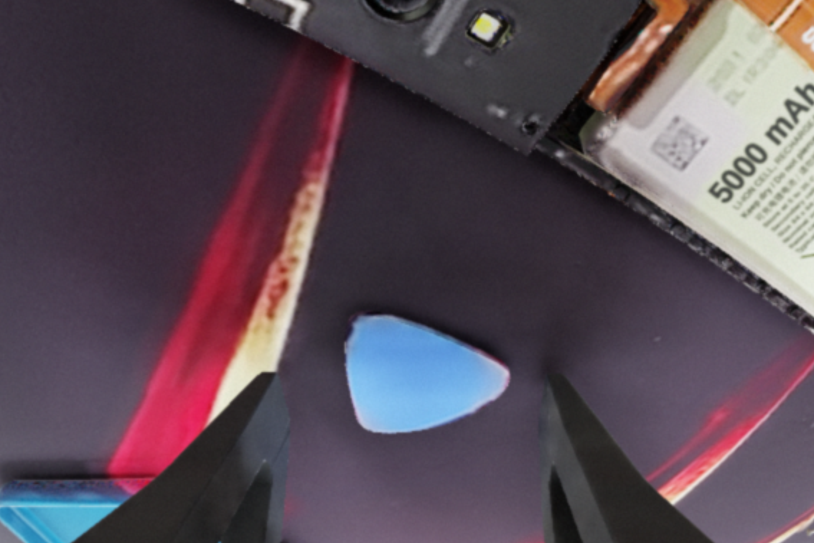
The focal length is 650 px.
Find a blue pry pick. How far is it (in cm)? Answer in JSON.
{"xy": [447, 378], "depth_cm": 11.5}
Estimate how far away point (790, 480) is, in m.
0.143
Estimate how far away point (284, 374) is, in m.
0.118
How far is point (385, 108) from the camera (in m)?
0.085
